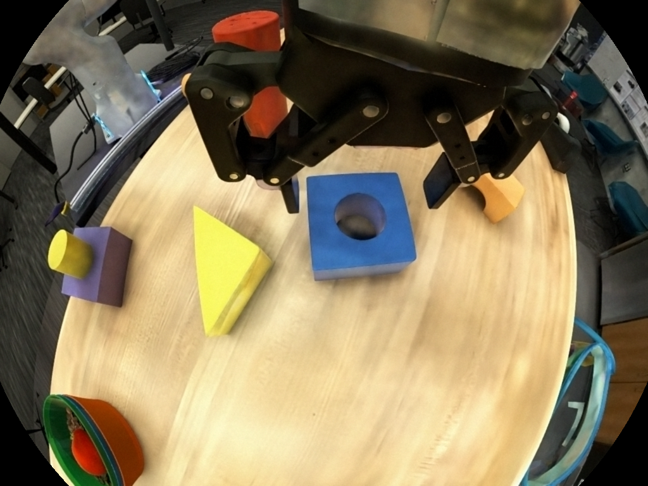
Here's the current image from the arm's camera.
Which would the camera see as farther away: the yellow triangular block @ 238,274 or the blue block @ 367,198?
the blue block
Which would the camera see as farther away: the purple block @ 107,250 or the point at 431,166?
the point at 431,166
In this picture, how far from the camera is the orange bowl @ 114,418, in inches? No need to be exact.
roughly 5 inches
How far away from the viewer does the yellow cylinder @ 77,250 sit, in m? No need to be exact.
roughly 0.14 metres
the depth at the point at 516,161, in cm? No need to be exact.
roughly 9 centimetres
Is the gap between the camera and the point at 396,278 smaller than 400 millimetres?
yes
